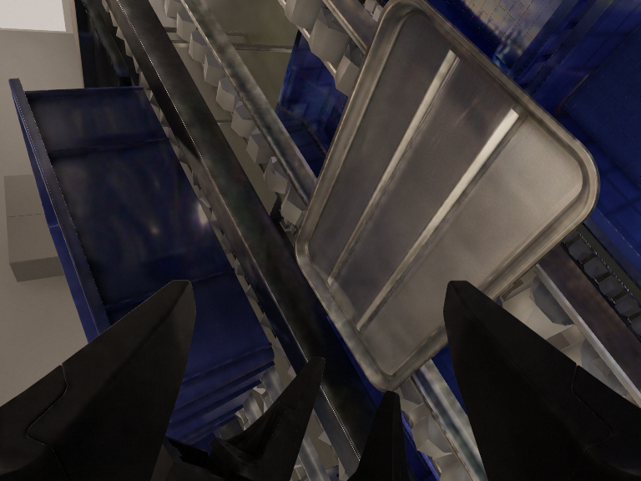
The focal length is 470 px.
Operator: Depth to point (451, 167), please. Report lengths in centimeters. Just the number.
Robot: 25.4
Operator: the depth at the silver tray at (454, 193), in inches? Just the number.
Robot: 10.1
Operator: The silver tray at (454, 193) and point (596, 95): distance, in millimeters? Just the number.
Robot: 593
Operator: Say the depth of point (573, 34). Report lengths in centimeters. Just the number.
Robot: 60.6
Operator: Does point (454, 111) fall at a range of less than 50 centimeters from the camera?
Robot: Yes
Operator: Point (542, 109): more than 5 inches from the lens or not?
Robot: Yes
